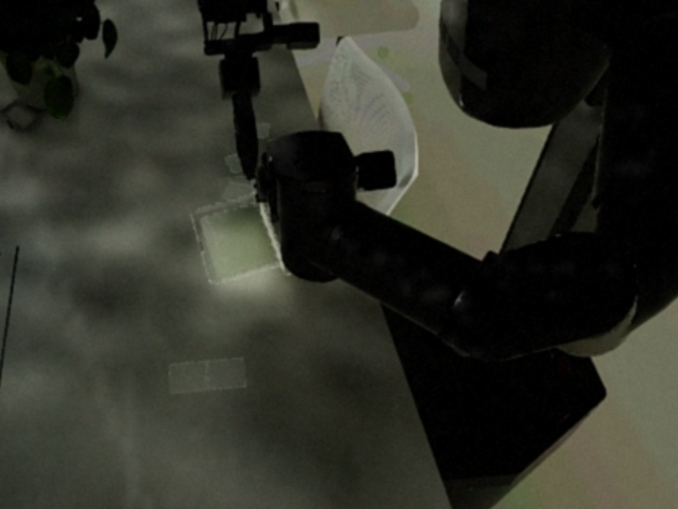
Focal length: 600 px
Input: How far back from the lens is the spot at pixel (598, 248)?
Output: 428 millimeters
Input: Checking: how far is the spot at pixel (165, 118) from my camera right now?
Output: 1245 millimeters
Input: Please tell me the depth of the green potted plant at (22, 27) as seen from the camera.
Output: 1080 millimeters
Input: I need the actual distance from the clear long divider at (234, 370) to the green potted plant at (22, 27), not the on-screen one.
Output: 753 millimeters
